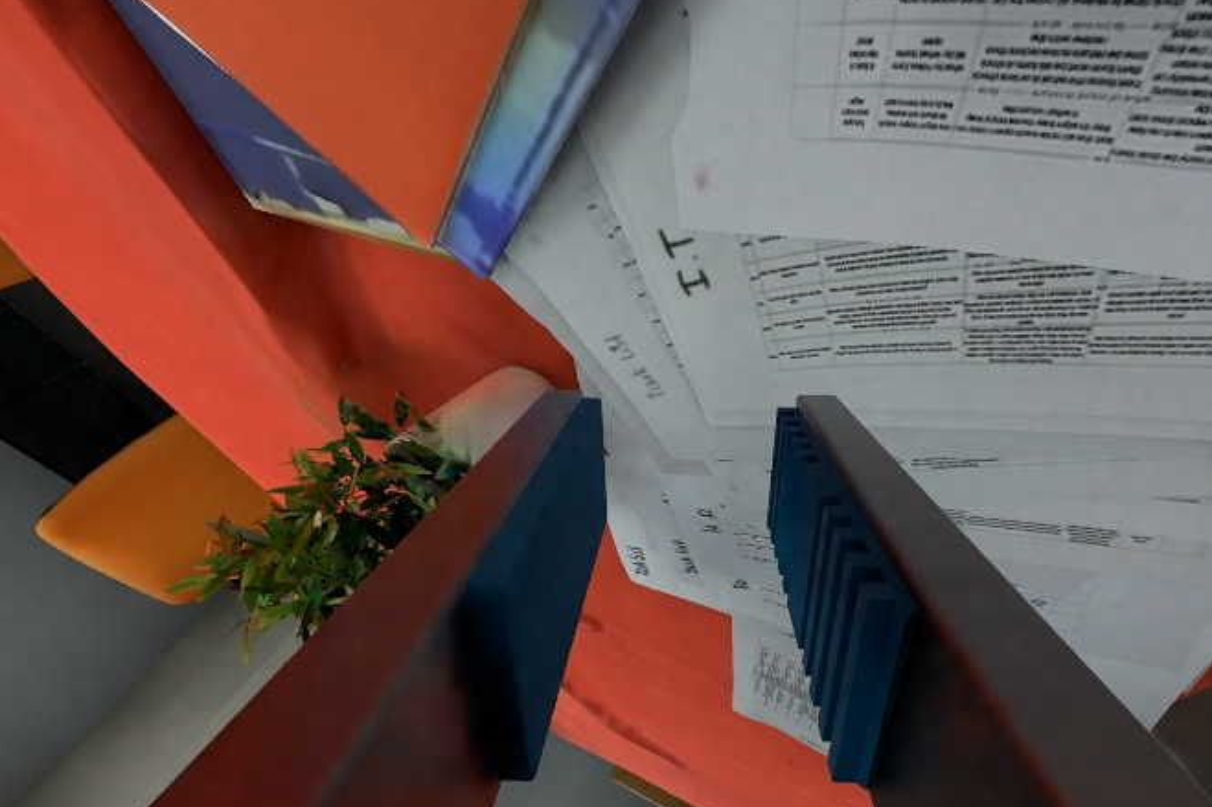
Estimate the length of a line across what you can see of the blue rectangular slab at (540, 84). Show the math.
Real span ≈ 2.9 cm
Edges: (506, 66), (582, 107)
Apparent span = √((582 - 506)² + (107 - 66)²) = 86 px
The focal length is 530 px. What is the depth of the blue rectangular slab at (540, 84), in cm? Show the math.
Distance from the camera = focal length · real span / apparent span = 530 · 2.9 / 86 = 17.9 cm
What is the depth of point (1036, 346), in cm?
21.1
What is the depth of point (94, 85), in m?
0.255
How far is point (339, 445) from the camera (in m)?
0.361
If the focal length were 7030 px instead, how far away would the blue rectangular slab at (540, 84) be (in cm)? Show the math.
Distance from the camera = focal length · real span / apparent span = 7030 · 2.9 / 86 = 237.1 cm
